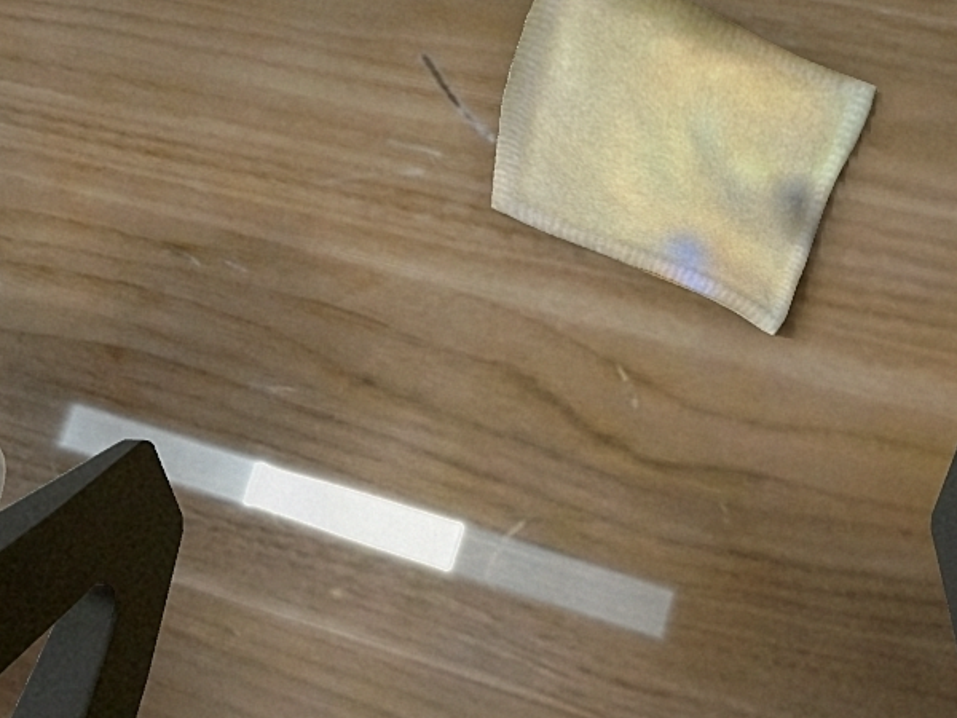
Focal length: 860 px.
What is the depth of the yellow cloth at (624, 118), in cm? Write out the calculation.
Actual span: about 9.9 cm
Opposite edges: (510, 67), (824, 208)
Span in the image = sqrt((824 - 510)^2 + (208 - 67)^2) = 344 px
Depth = focal length * actual span / span in the image = 860 * 9.9 / 344 = 24.8 cm
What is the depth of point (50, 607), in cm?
7.4
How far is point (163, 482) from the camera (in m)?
0.094
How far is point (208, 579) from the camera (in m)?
0.253
